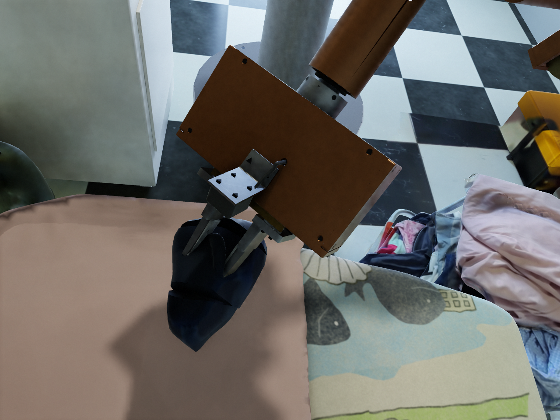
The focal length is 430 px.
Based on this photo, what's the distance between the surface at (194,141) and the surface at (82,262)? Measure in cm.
24.9

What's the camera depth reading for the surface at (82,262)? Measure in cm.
49.2

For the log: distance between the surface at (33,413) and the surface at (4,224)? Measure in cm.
22.2

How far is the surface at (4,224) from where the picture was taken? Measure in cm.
50.4

